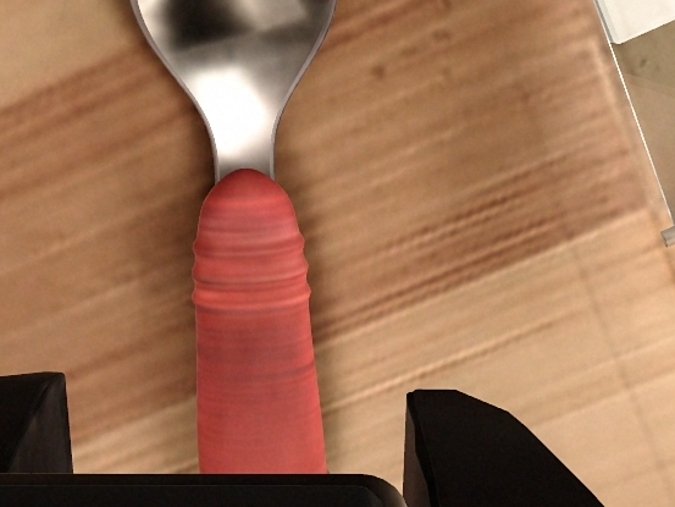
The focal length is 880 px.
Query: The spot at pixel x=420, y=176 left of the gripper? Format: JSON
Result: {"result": false}
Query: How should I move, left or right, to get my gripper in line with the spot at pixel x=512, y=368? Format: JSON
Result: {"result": "right"}
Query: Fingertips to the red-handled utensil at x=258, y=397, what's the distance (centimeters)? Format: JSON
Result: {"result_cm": 2.2}
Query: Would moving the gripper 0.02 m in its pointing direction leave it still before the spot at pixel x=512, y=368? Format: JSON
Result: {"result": true}
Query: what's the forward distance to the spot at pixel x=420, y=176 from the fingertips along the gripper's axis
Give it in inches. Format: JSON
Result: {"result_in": 1.5}
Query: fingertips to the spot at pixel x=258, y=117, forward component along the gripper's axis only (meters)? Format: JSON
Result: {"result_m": 0.035}
